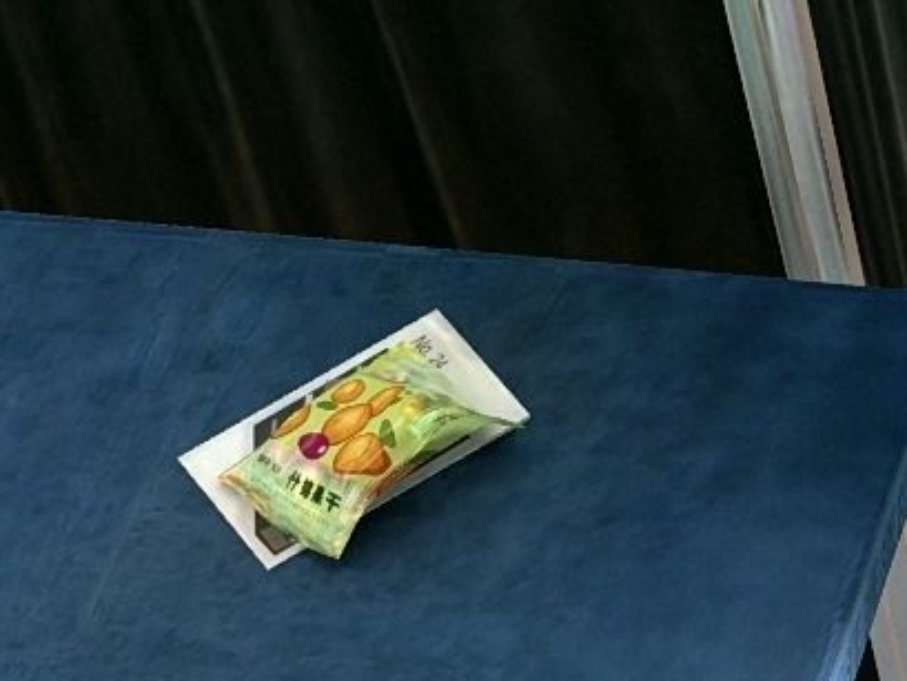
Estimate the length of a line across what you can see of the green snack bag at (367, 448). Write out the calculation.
Actual span ~ 10.6 cm
Endpoints: (266, 520), (456, 386)
Span in pixels = sqrt((456 - 266)**2 + (520 - 386)**2) = 232 px
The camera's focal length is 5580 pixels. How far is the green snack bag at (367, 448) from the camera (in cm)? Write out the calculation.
Depth = focal length * actual span / span in pixels = 5580 * 10.6 / 232 = 254.9 cm
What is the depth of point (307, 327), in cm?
258.1
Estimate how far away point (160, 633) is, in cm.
246.7
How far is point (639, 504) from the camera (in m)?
2.452
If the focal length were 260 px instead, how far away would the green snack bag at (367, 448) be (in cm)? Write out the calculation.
Depth = focal length * actual span / span in pixels = 260 * 10.6 / 232 = 11.9 cm
